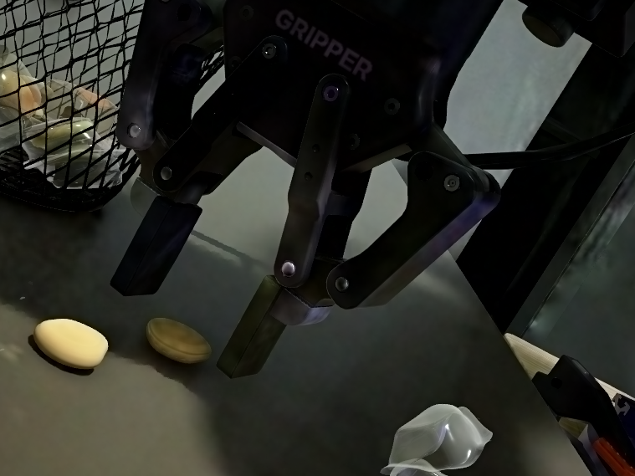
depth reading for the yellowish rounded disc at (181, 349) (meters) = 0.396
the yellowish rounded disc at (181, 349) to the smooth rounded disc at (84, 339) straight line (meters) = 0.047
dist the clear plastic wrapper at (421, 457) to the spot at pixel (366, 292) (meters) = 0.054
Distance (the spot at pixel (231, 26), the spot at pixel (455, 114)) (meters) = 1.526
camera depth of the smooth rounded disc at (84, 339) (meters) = 0.357
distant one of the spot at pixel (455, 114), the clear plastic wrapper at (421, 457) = spot at pixel (455, 114)
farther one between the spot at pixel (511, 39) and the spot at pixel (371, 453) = spot at pixel (511, 39)
